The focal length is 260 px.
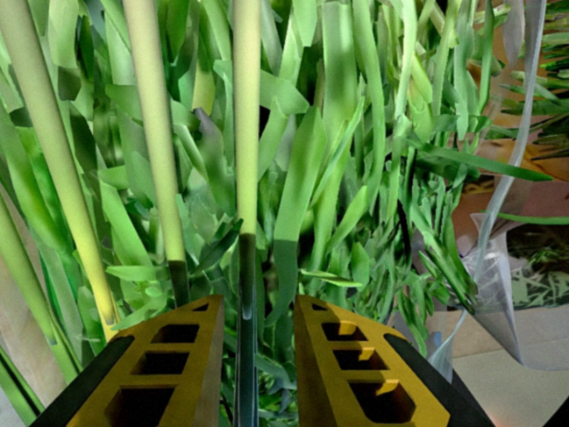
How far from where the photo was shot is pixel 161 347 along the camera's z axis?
0.06 meters

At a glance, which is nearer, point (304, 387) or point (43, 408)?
point (304, 387)

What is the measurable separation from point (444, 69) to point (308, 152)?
10.0cm

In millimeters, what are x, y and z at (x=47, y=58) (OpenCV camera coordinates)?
(-94, -61, 101)

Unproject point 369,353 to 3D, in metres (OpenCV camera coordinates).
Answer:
(0.021, 0.035, 0.066)

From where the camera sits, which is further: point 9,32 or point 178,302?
point 178,302

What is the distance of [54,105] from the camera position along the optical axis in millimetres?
68

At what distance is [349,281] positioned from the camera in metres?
0.09

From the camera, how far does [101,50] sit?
0.319 feet

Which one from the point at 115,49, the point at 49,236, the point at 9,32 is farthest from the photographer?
the point at 49,236

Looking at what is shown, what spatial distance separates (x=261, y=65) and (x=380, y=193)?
95mm

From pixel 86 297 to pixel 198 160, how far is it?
0.09 m

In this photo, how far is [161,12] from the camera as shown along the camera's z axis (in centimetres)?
9.3

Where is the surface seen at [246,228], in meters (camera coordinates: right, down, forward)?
(-0.013, 0.005, 0.086)

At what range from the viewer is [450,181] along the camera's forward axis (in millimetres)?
156

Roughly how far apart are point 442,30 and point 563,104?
0.382 feet

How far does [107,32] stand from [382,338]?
0.385 ft

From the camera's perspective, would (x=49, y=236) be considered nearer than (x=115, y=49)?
No

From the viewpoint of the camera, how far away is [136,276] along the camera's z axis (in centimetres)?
8.6

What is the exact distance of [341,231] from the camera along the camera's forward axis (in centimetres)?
11.3

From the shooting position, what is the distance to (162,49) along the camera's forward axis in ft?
0.32

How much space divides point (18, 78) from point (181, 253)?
0.205 feet

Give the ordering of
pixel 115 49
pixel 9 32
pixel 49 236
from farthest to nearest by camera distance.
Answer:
pixel 49 236, pixel 115 49, pixel 9 32
